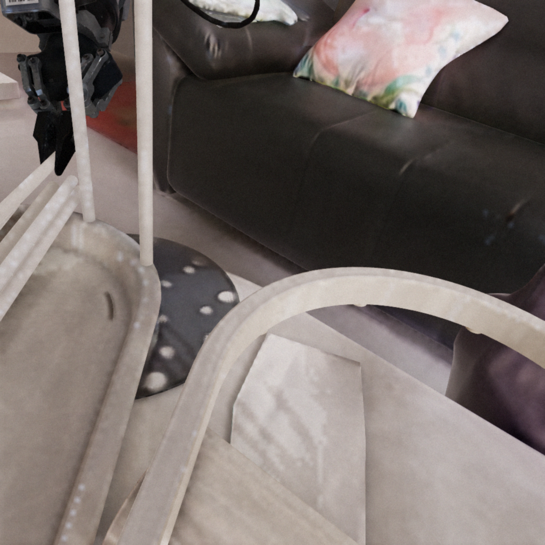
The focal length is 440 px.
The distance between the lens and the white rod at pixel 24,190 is 34.5 centimeters.
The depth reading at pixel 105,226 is 38.1 centimeters.
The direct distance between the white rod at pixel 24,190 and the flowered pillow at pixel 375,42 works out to 102.7 centimeters.
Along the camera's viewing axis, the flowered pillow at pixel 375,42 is 110.9 centimeters out.
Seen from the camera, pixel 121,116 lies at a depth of 180.3 centimeters.
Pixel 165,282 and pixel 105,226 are 7.1 centimeters apart.
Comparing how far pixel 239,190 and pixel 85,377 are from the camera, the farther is pixel 239,190.
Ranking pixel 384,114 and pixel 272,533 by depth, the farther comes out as pixel 384,114.
